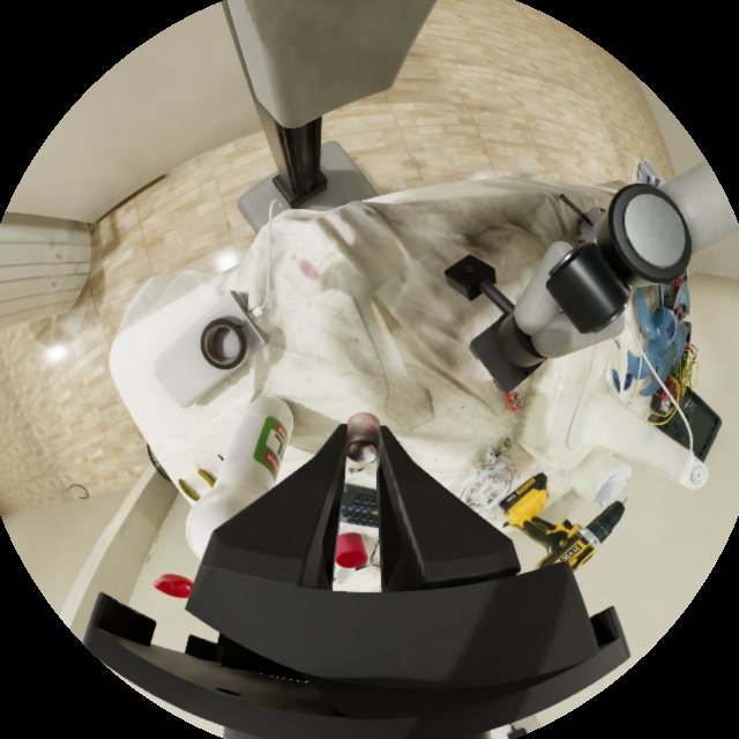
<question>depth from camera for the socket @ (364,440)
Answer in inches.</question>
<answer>about 4.1 in</answer>
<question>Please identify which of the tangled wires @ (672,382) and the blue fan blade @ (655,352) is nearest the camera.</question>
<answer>the blue fan blade</answer>
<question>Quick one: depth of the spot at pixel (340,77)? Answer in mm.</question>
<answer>about 163 mm</answer>
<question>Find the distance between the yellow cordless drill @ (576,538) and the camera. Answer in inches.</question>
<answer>about 12.0 in</answer>
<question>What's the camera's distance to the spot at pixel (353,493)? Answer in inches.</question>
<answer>about 14.3 in</answer>
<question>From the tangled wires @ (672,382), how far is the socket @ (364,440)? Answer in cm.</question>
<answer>about 104.3 cm</answer>
